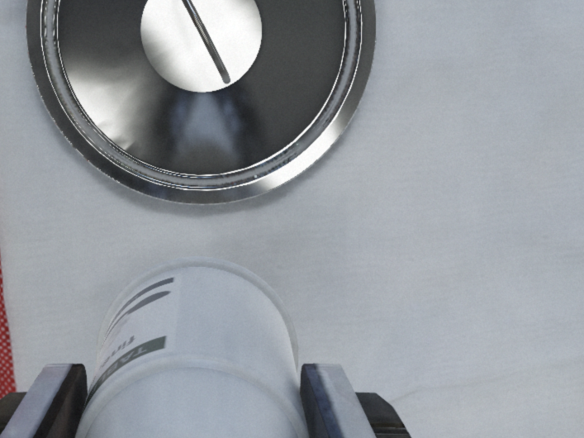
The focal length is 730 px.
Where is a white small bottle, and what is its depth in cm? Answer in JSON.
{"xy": [195, 335], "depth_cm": 11.9}
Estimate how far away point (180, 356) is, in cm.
11.1
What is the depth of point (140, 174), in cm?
21.3
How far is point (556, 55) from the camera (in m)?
0.213
